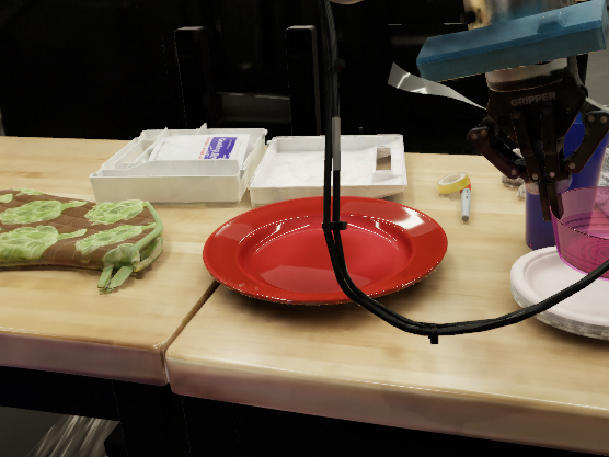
Work out how far the spot at column 110, row 195 is from the camera's viewpoint. Report lengths in cm. Roughly is fine. Leave out the unit.
Answer: 90
Work out how far the yellow tape roll located at column 456, row 179 is from the camera's viewpoint. Report lengths in cm. Roughly is fine. Leave out the unit.
Answer: 89
Find the distance between the spot at column 222, row 236 and the camera. Report lengths in cm. Roughly is fine. Leave out the unit.
Answer: 74
Where along the depth axis is the spot at column 471, row 238, counting from the camera (cm)? Roughly is fine. Leave out the unit.
Answer: 75
How far is the spot at column 264, row 392 from where the picture was taken (cm)? Roughly is fine. Leave out the unit.
Answer: 56
